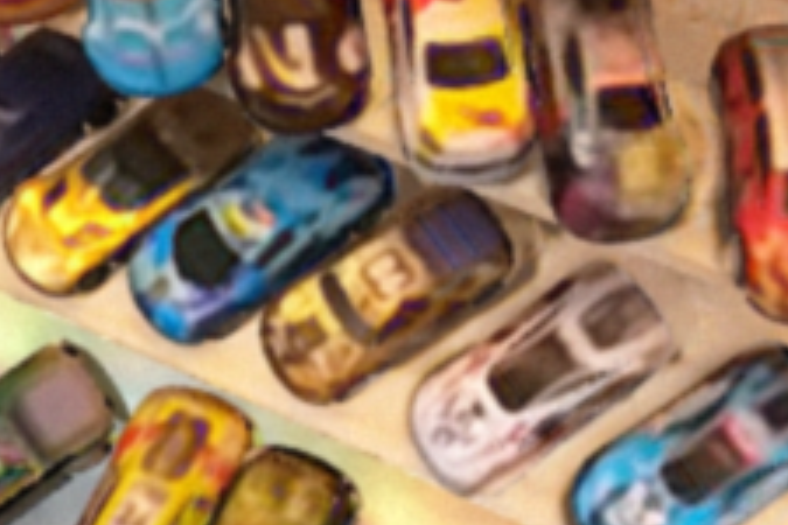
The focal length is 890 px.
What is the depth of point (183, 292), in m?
0.214
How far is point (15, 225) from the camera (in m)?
0.225
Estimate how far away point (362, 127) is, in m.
0.201
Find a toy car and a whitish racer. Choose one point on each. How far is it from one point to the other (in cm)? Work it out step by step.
Toy car: pixel (611, 120), depth ~ 18.4 cm
Whitish racer: pixel (520, 414), depth ~ 19.7 cm
Gap in the image plane ~ 6.6 cm
Depth gap = 19.7 - 18.4 = 1.3 cm
Total distance = sqrt(gap in the image plane**2 + depth gap**2) = sqrt(6.6**2 + 1.3**2) = 6.7 cm
